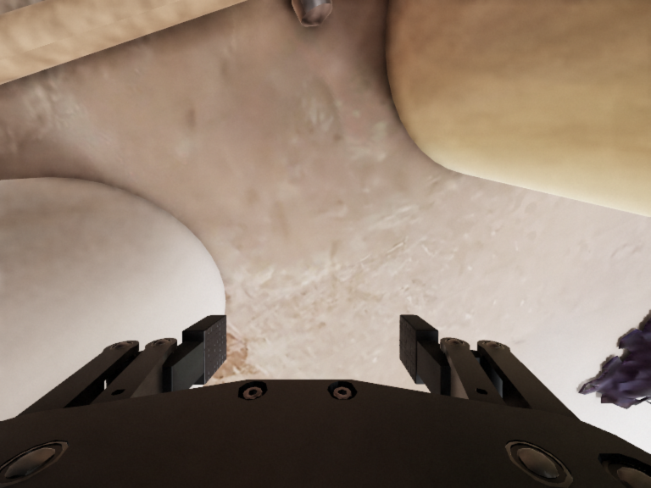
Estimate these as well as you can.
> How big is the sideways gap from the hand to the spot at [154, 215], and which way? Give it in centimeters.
left 14.0
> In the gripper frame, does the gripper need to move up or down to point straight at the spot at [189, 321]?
down
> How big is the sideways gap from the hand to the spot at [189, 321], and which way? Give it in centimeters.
left 9.2
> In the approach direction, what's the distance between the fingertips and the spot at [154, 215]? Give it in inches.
4.1
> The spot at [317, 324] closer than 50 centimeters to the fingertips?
Yes.
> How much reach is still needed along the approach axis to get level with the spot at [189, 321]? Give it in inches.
2.8
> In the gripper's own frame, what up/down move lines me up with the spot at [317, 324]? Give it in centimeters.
down 6.6
